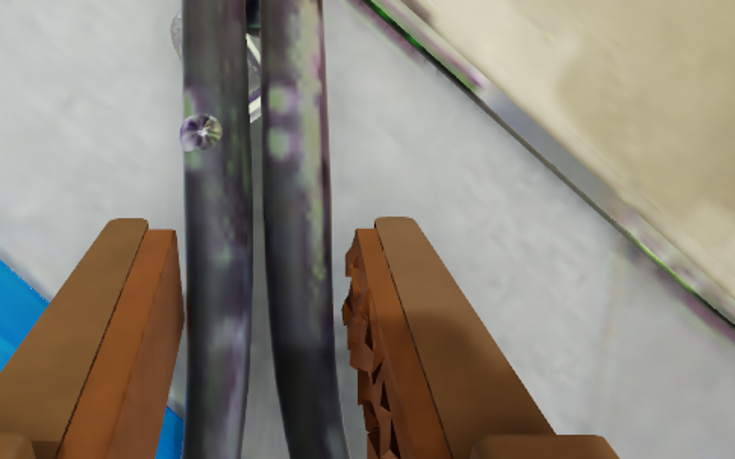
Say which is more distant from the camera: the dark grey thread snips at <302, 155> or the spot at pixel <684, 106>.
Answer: The spot at pixel <684, 106>.
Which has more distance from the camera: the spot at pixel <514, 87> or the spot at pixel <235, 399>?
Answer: The spot at pixel <514, 87>.
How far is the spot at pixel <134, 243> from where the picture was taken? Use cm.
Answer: 6 cm.
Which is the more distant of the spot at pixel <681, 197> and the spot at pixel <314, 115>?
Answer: The spot at pixel <681, 197>.
